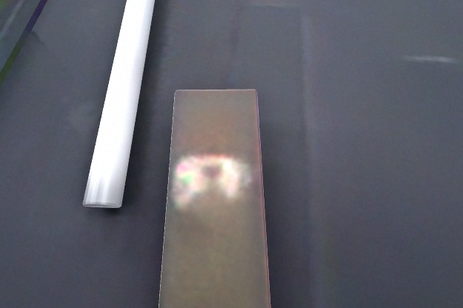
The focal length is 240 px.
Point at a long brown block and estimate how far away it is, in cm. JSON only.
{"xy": [213, 172], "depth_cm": 12.8}
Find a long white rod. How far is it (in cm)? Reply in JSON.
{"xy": [123, 98], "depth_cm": 16.5}
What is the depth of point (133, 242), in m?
0.152
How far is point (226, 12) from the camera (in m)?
0.220
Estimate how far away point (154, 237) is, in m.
0.153
